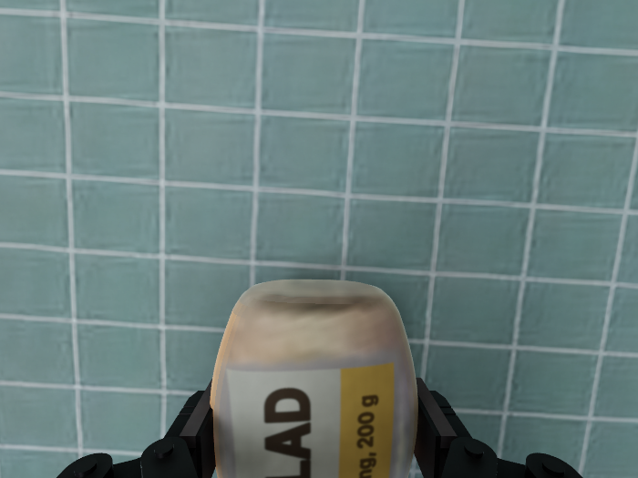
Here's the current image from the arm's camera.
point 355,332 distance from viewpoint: 4.1 inches
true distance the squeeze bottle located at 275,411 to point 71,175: 6.1 inches
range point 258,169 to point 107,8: 4.1 inches
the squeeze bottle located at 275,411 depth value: 4.1 inches
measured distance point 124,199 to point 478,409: 8.8 inches
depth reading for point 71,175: 6.4 inches
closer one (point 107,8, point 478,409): Point 107,8
